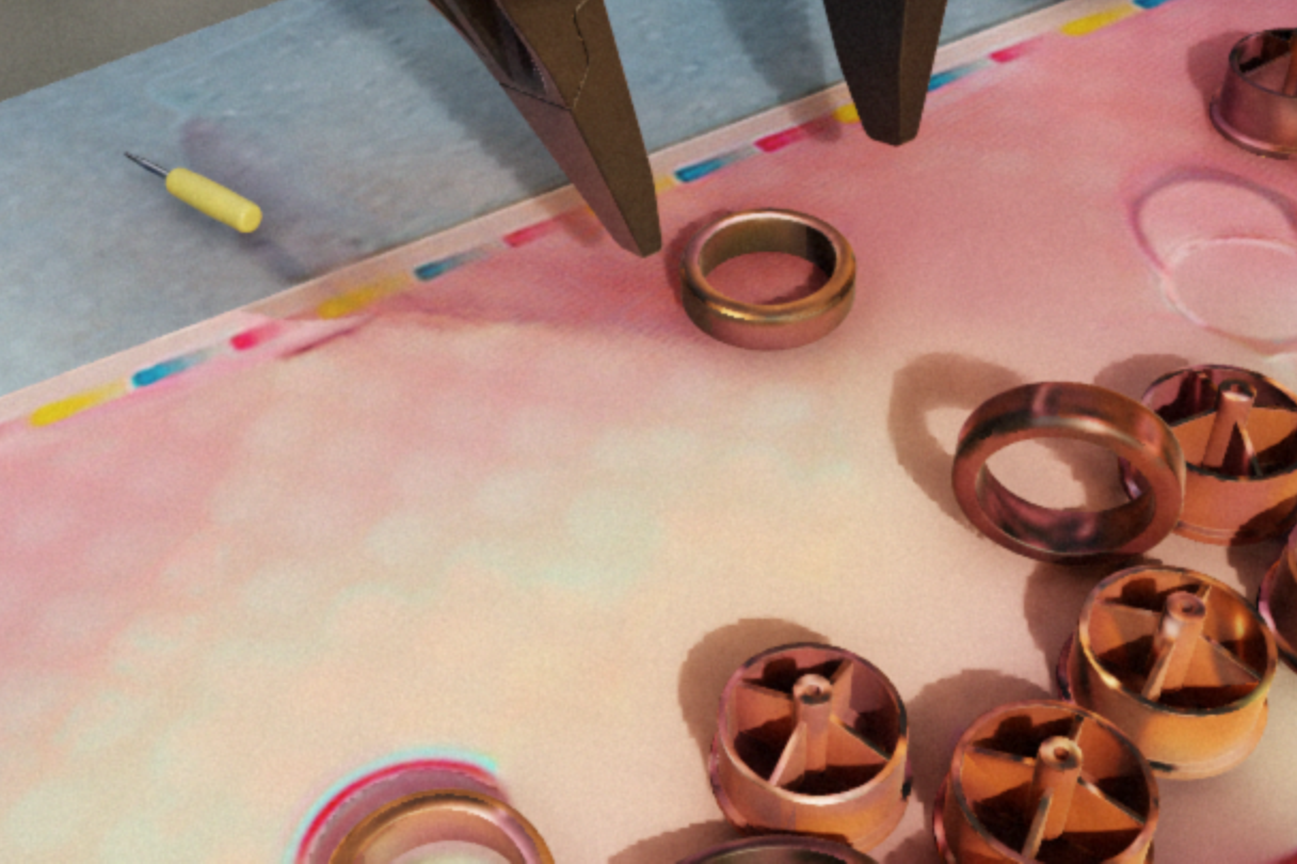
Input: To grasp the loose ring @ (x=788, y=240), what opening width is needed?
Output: Roughly 3.2 cm.
